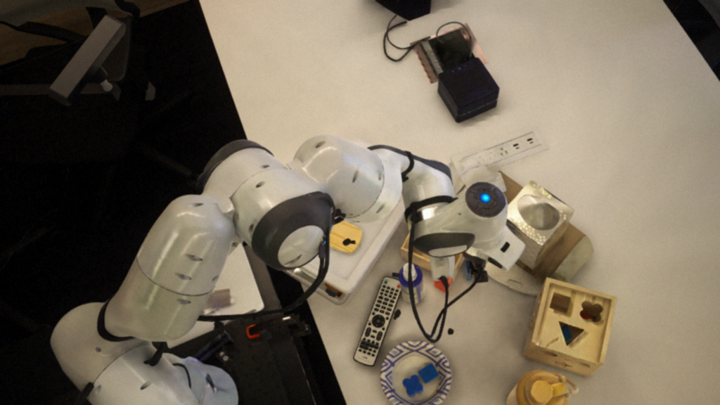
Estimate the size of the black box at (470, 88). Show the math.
Real size ≈ 13.9 cm
Edges: (443, 101), (493, 78)
Size in pixels = √((493 - 443)² + (101 - 78)²) = 55 px
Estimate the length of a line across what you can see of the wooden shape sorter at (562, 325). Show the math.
Real size ≈ 15.3 cm
Edges: (532, 317), (609, 338)
Size in pixels = √((609 - 532)² + (338 - 317)²) = 80 px
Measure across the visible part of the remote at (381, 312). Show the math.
Real size ≈ 20.6 cm
Edges: (362, 364), (395, 278)
Size in pixels = √((395 - 362)² + (364 - 278)²) = 92 px
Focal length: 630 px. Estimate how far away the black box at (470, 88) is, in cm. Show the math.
Depth = focal length · real size / size in pixels = 630 · 13.9 / 55 = 159.2 cm
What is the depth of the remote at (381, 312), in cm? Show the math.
Depth = focal length · real size / size in pixels = 630 · 20.6 / 92 = 141.1 cm
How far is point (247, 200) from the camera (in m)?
0.814
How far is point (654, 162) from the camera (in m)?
1.515
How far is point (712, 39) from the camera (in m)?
1.707
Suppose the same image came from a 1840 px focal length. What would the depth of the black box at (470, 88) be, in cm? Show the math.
Depth = focal length · real size / size in pixels = 1840 · 13.9 / 55 = 465.0 cm
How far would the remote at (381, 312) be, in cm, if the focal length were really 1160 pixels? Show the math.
Depth = focal length · real size / size in pixels = 1160 · 20.6 / 92 = 259.7 cm
